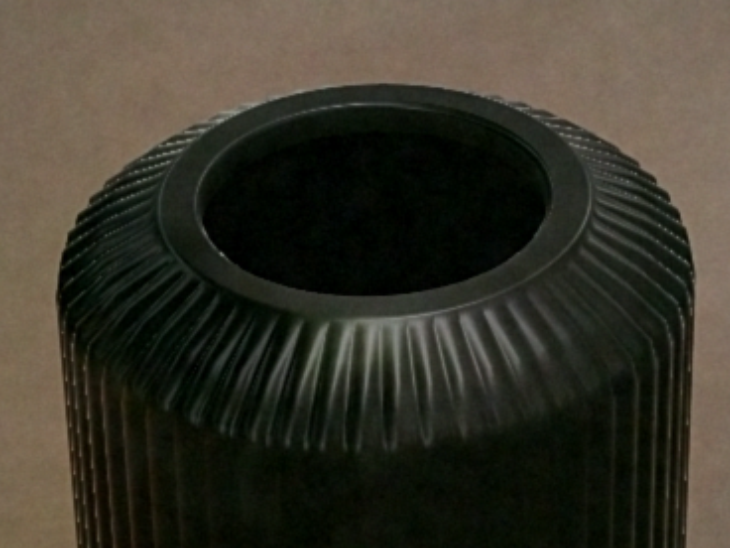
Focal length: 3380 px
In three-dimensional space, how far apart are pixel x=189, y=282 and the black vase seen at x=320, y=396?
2.8 cm
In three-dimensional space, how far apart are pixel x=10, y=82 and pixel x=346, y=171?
41.8 cm
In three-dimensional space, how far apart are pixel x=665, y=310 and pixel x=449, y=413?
4.0 cm
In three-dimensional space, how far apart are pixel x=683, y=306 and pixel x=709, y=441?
31.1 cm
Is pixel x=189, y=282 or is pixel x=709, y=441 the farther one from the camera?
pixel x=709, y=441
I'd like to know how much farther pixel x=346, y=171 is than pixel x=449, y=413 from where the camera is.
8.2 cm
